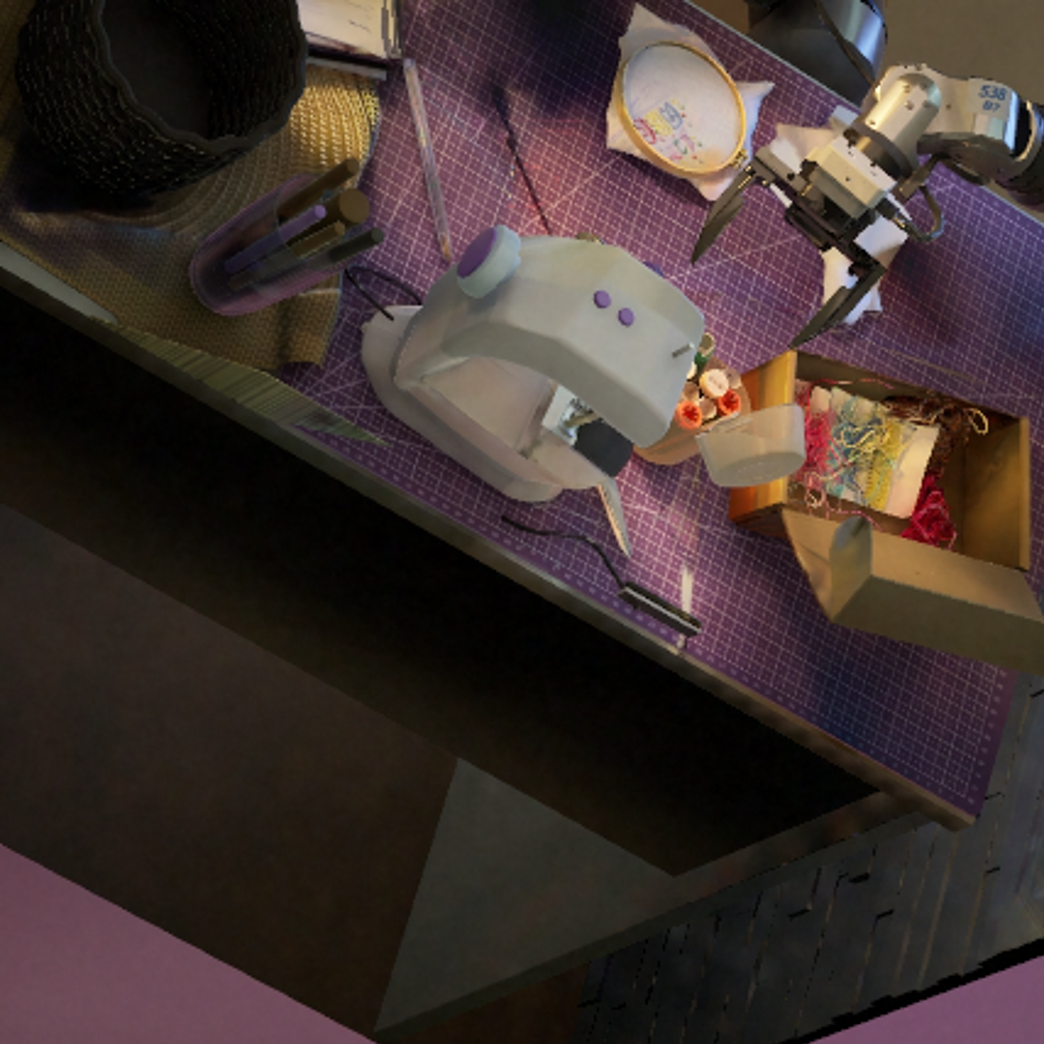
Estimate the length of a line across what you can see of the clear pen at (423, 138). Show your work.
Real size ≈ 14.0 cm
Edge pixels: (408, 59), (448, 261)
Size in pixels = √((448 - 408)² + (261 - 59)²) = 206 px
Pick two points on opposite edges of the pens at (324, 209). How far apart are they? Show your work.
Real size ≈ 5.6 cm
Edge pixels: (283, 237), (356, 189)
Size in pixels = √((356 - 283)² + (237 - 189)²) = 87 px
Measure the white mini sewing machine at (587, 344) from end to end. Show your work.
Real size ≈ 22.7 cm
Edge pixels: (380, 400), (701, 314)
Size in pixels = √((701 - 380)² + (400 - 314)²) = 332 px
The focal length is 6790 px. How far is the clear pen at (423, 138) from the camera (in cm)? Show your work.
Distance from the camera = focal length · real size / size in pixels = 6790 · 14.0 / 206 = 461.5 cm
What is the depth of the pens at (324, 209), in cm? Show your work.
Distance from the camera = focal length · real size / size in pixels = 6790 · 5.6 / 87 = 437.1 cm
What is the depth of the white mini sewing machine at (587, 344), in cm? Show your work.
Distance from the camera = focal length · real size / size in pixels = 6790 · 22.7 / 332 = 464.3 cm
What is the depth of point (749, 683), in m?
4.57
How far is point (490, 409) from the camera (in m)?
4.43
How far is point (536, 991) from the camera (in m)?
5.30
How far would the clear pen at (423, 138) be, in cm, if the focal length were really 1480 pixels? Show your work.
Distance from the camera = focal length · real size / size in pixels = 1480 · 14.0 / 206 = 100.6 cm
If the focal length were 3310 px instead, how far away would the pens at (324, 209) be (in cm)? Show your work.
Distance from the camera = focal length · real size / size in pixels = 3310 · 5.6 / 87 = 213.1 cm
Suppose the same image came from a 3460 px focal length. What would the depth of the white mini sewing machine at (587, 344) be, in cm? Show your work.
Distance from the camera = focal length · real size / size in pixels = 3460 · 22.7 / 332 = 236.6 cm
